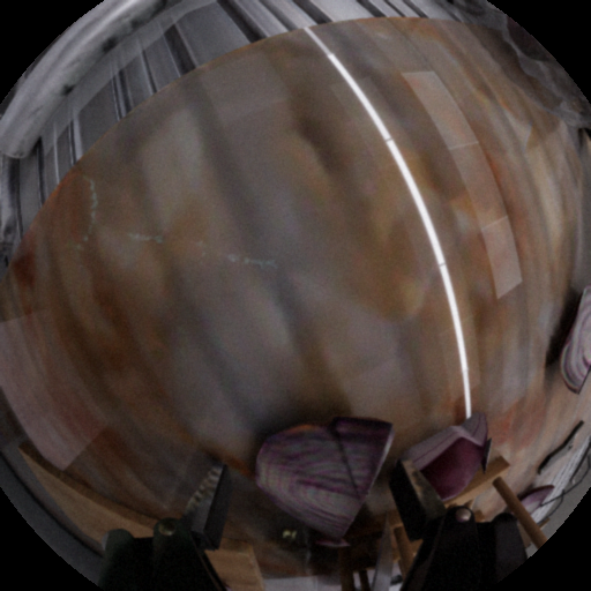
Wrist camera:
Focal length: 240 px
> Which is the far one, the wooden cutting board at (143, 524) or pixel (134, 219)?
It's the wooden cutting board at (143, 524).
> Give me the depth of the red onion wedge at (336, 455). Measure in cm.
Roughly 7.7 cm.
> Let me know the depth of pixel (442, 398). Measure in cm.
I'd say 10.4 cm.
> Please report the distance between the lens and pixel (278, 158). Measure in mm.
Maybe 86 mm.
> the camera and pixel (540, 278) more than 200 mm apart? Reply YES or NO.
NO
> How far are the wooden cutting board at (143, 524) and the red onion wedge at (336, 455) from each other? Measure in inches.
About 8.5 in.
